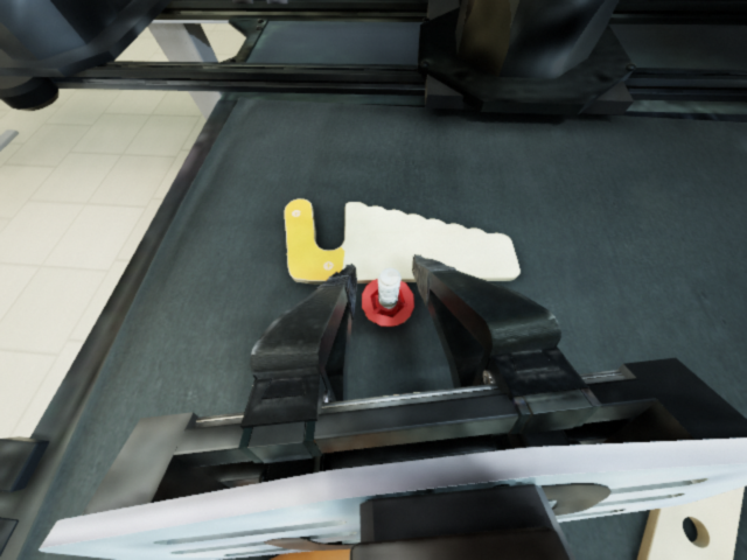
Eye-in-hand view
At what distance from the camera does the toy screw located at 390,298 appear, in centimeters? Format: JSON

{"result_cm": 14.3}

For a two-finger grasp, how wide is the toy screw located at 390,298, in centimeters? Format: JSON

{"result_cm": 3.3}

